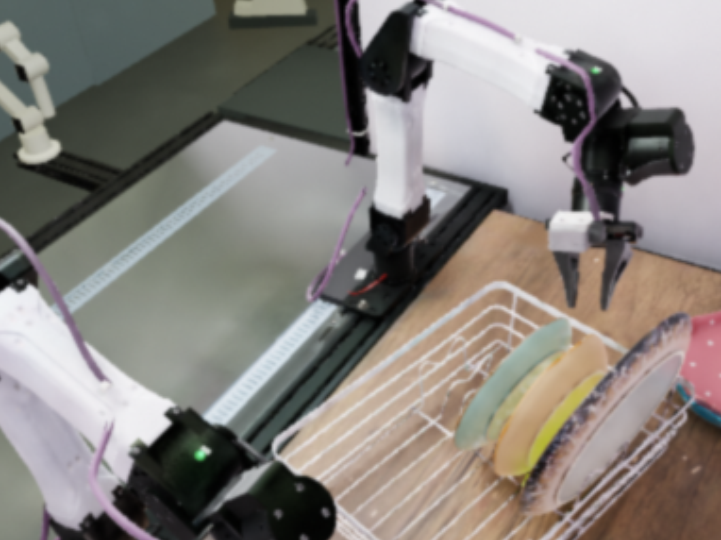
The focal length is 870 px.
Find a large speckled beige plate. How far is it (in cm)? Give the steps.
Position in the image: (644, 365)
Endpoints: (525, 515), (690, 322)
Size in pixels = sqrt((690 - 525)**2 + (515 - 322)**2) = 254 px
Real size ~ 26.0 cm
Distance from the camera = focal length * real size / size in pixels = 870 * 26.0 / 254 = 89.1 cm
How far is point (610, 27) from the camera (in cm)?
126.3
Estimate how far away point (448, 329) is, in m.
1.282
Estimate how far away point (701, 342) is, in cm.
117.9
